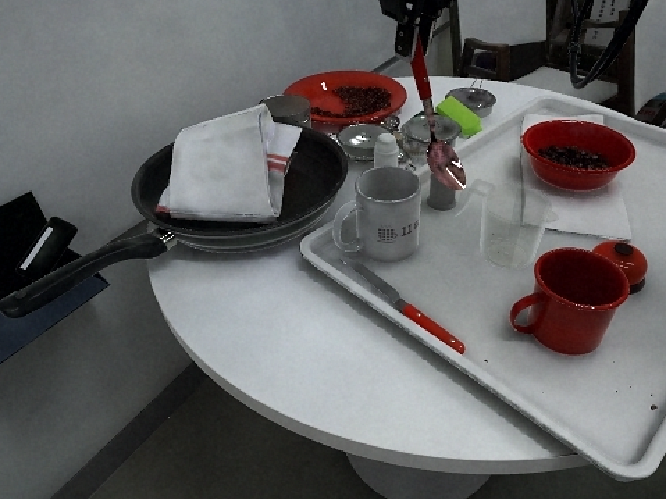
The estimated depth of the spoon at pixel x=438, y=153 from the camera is 21.4 in.
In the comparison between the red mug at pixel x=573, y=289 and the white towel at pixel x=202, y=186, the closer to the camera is the red mug.
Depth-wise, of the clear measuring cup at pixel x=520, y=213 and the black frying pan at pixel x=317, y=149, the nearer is the clear measuring cup.
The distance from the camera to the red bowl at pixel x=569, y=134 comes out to 31.2 in.
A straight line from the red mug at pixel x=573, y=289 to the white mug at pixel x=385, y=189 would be 10.4 in long.
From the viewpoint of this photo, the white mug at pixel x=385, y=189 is 26.1 in away.
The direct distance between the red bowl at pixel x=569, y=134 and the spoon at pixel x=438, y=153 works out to 15.0 in.
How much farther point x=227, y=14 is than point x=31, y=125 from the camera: 9.5 in.
